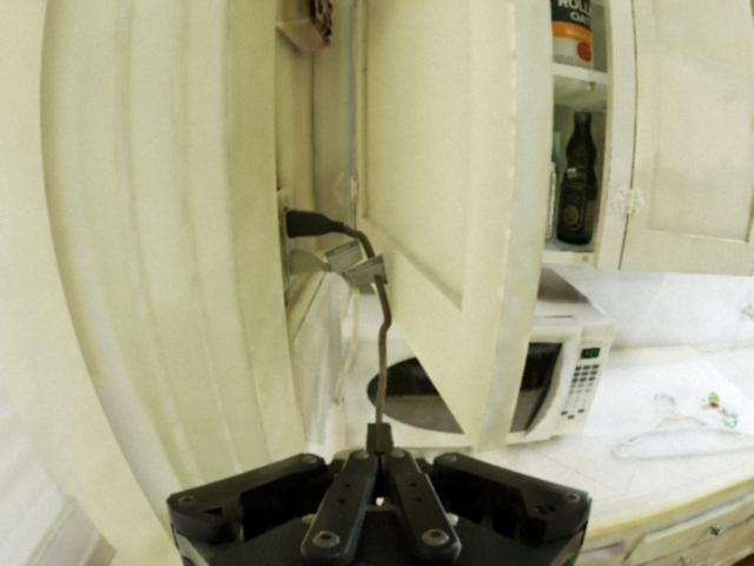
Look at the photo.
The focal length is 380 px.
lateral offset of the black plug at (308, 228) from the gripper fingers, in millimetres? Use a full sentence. For the fingers to line up with the black plug at (308, 228), the hand should shift 67 millimetres left.
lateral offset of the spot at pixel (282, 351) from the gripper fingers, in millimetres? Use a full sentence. For the fingers to line up with the spot at pixel (282, 351), the hand should shift 77 millimetres left.
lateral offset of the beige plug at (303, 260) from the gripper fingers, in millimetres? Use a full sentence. For the fingers to line up with the beige plug at (303, 260), the hand should shift 74 millimetres left.
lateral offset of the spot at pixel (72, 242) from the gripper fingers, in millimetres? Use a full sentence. For the fingers to line up with the spot at pixel (72, 242), the hand should shift 186 millimetres left.
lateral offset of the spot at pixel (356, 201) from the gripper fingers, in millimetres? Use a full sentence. For the fingers to line up with the spot at pixel (356, 201), the hand should shift 30 millimetres left.
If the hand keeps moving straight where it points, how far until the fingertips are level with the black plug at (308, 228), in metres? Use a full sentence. The approach-axis offset between the TCP and the black plug at (308, 228) is 0.186 metres.
